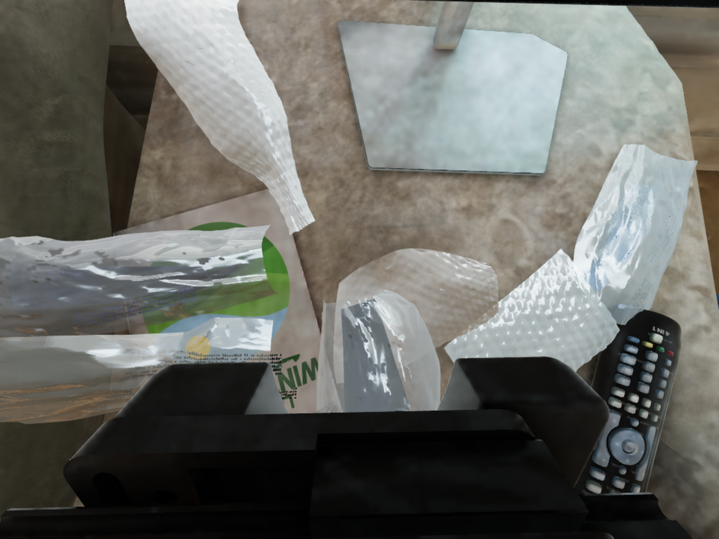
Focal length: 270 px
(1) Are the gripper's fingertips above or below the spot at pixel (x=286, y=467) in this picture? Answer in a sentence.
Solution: The gripper's fingertips appear above the spot at pixel (x=286, y=467) in the picture.
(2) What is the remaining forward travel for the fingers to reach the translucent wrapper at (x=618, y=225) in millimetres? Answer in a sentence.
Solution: Along the tool axis, the translucent wrapper at (x=618, y=225) sits beyond the tool tip by 116 mm.
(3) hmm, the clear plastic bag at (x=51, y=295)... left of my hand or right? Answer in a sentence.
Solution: The lateral correction needed for the clear plastic bag at (x=51, y=295) is to the left.
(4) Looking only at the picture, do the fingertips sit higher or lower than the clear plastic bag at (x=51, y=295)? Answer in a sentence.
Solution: In the picture, the fingertips appear lower than the clear plastic bag at (x=51, y=295).
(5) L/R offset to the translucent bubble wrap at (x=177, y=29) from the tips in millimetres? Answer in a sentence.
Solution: The left-right offset of the translucent bubble wrap at (x=177, y=29) with respect to the end effector is 147 mm left.
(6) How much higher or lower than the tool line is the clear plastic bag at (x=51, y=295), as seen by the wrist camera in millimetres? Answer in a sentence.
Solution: The vertical component of the clear plastic bag at (x=51, y=295)'s offset from the gripper axis, in the wrist image, is 53 mm up.
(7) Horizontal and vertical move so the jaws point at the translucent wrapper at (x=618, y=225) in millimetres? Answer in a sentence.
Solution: You point straight at the translucent wrapper at (x=618, y=225) after moving 223 mm right and 71 mm up.
